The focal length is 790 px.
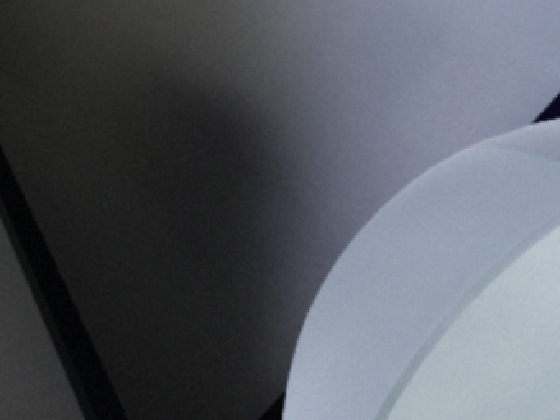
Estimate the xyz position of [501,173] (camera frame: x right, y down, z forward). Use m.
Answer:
(0.030, -0.005, 0.107)

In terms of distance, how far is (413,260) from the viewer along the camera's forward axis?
10.4 cm

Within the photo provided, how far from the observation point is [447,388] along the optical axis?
168 millimetres

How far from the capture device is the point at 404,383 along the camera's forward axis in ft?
0.305

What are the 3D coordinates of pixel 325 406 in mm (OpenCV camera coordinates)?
(6, 26, 105)

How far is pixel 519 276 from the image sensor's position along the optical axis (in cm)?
16.4

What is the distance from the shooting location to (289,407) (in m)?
0.121

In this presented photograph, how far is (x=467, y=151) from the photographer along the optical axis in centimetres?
12.4

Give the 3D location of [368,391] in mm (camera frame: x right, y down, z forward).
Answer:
(11, 22, 96)

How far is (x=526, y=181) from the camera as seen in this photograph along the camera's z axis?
0.101 meters

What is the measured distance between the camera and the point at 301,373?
11.9cm

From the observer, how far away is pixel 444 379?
0.549 feet
